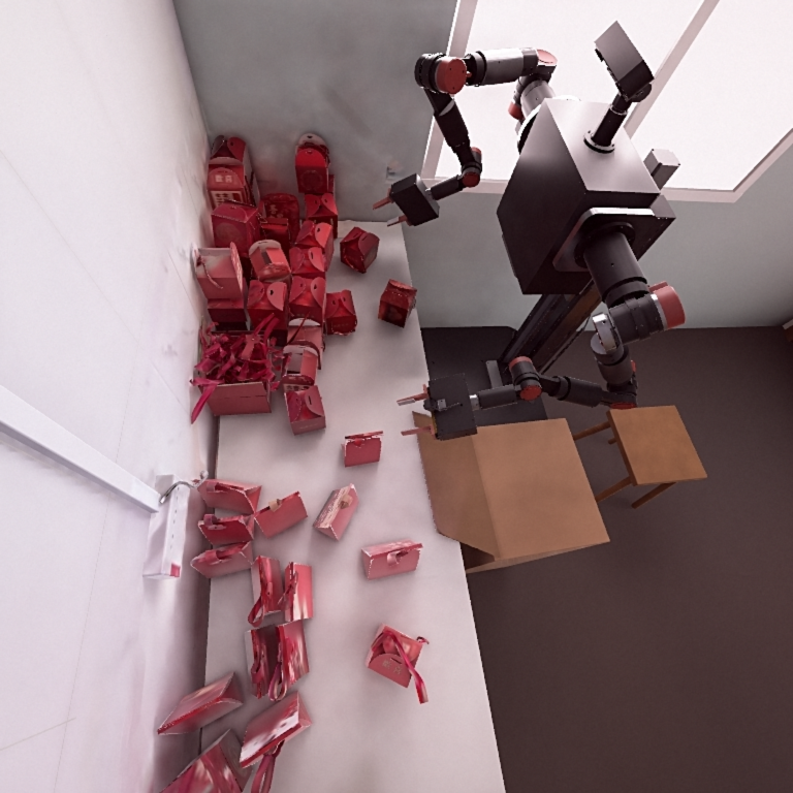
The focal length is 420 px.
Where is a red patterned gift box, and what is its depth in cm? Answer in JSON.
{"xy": [403, 304], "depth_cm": 125.4}
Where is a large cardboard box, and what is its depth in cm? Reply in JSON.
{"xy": [528, 505], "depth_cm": 113.4}
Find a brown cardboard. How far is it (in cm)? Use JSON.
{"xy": [447, 458], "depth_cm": 115.6}
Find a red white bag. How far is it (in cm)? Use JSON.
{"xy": [257, 736], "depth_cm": 75.8}
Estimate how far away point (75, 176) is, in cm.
52.9
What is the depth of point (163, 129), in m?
0.847
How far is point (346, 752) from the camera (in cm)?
84.9
